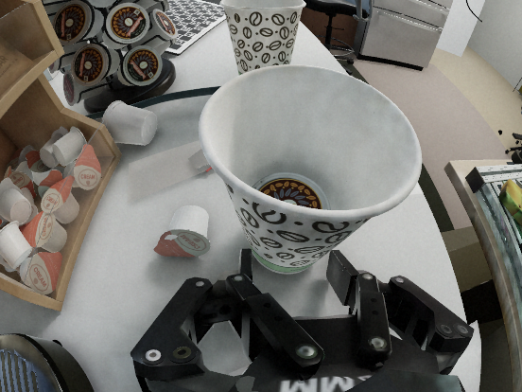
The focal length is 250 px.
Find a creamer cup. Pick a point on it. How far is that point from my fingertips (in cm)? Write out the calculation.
Where the fingertips would meet: pixel (289, 260), depth ≈ 17.0 cm
Creamer cup: pixel (181, 229), depth ≈ 15.5 cm
Ahead = object depth - fingertip depth = 15.5 - 17.0 = -1.5 cm
Right of the fingertips ≈ -7.2 cm
Down from the fingertips ≈ -2.1 cm
Straight-line distance = √(ahead² + right² + down²) = √((-1.5)² + (-7.2)² + (-2.1)²) = 7.6 cm
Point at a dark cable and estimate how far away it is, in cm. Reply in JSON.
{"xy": [194, 94], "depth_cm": 22.7}
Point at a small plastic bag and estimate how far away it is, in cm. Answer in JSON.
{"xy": [164, 169], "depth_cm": 21.6}
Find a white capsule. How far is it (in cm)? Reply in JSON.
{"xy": [142, 125], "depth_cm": 20.7}
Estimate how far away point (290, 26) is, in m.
0.187
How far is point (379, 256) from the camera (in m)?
0.179
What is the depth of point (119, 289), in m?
0.171
